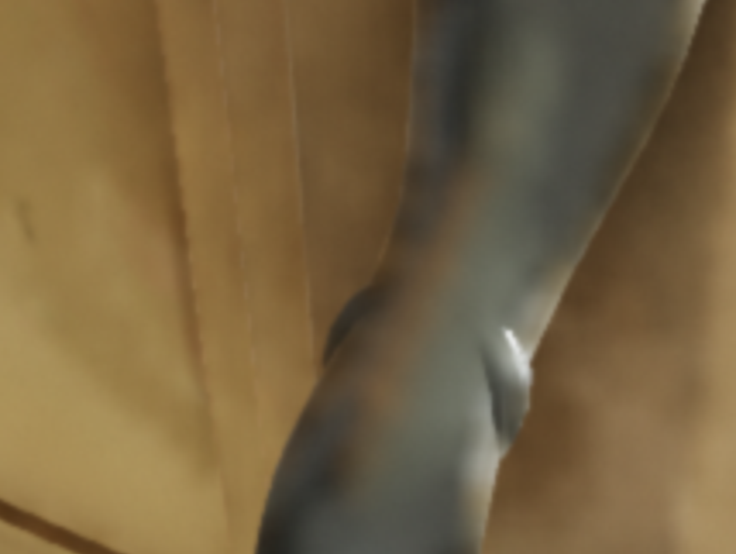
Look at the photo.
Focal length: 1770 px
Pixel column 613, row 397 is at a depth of 4.5 inches.
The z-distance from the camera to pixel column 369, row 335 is 3.3 inches.
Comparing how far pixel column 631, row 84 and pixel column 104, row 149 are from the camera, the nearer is pixel column 631, row 84.
